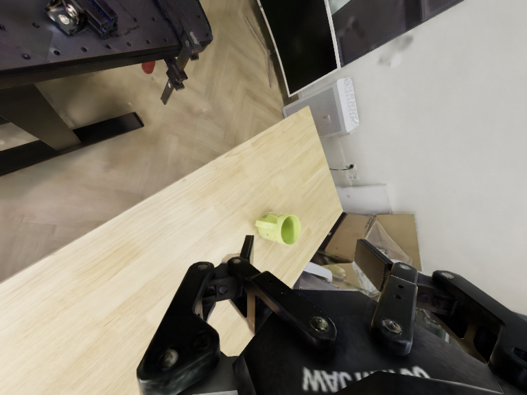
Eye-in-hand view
[request] Fingertips to point (136,343): how far?
[reply] about 41.7 cm
[request] Fingertips to the lime-green mug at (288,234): how far?
[reply] about 38.3 cm
[request] Fingertips to point (195,218): how far?
[reply] about 31.9 cm
[request] Fingertips to point (202,228): how far?
[reply] about 32.2 cm
